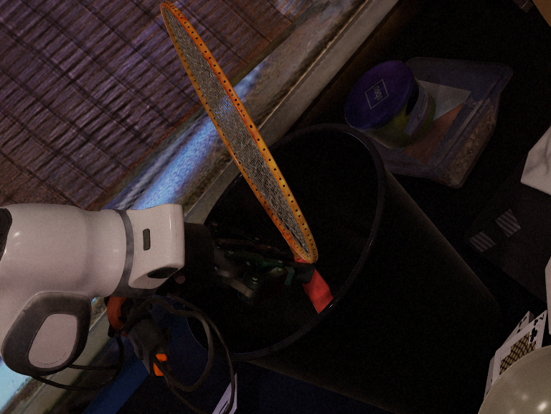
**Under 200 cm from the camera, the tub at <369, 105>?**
nope

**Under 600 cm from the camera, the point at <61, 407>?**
yep

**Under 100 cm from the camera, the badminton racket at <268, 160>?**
nope

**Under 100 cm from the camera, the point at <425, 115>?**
nope

